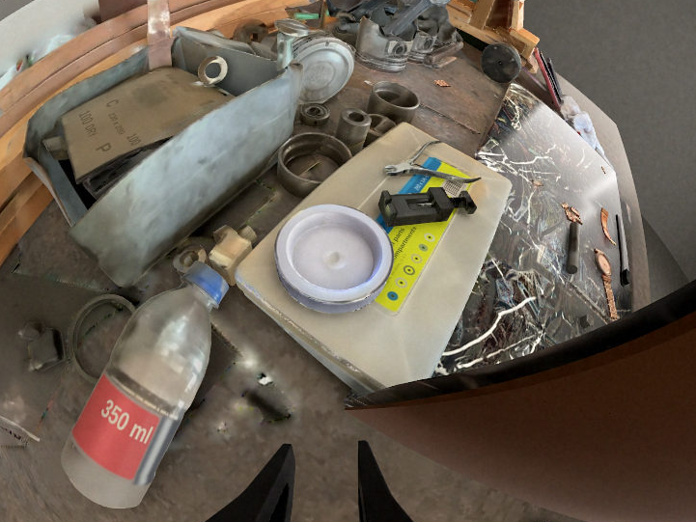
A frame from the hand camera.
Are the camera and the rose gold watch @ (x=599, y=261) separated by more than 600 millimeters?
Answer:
no
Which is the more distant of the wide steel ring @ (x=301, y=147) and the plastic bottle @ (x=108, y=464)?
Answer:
the wide steel ring
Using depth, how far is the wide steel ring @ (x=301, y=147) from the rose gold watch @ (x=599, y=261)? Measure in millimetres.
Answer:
444 millimeters
